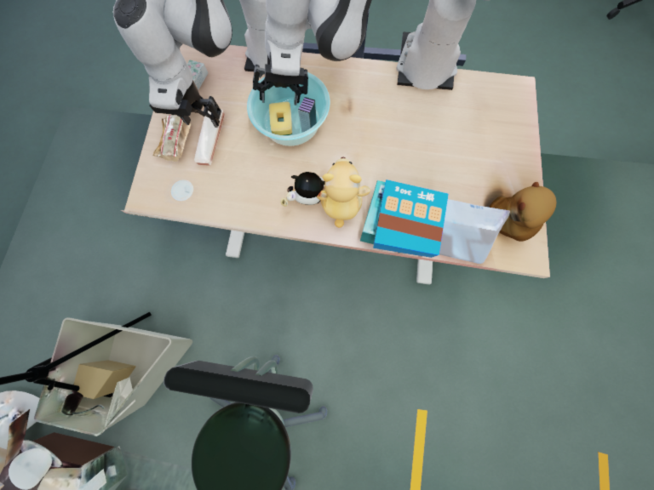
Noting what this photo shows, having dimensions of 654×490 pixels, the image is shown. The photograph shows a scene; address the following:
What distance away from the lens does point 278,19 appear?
0.599 meters

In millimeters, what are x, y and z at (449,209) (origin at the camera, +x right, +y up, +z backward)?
(294, 85, -732)

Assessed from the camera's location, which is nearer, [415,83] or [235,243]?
[415,83]

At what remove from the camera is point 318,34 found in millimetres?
597

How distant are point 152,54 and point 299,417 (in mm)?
1369

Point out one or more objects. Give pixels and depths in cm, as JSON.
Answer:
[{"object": "blue cookie box", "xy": [412, 224], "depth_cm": 69.8}, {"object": "light stand", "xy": [38, 372], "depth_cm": 110.5}, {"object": "yellow plush toy", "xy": [347, 195], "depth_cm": 68.4}, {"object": "brown plush toy", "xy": [537, 199], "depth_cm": 69.0}, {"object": "yellow sponge", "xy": [278, 111], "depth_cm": 89.9}, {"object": "swivel chair", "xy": [250, 434], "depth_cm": 88.7}]

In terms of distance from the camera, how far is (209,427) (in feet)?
2.926

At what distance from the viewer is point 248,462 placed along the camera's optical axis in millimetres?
869

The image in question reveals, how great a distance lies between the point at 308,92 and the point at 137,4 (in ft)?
1.554

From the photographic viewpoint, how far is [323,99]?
0.859 m

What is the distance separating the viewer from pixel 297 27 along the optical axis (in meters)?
0.624

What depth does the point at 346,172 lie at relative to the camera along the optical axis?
0.669 meters

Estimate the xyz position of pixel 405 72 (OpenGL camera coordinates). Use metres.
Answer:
(0.245, 0.539, -0.942)

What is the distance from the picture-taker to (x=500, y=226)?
72.3 cm

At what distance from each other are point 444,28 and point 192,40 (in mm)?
610

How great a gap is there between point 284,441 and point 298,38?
107.4cm

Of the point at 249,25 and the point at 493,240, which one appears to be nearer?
the point at 493,240

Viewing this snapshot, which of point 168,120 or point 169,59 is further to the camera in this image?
point 168,120
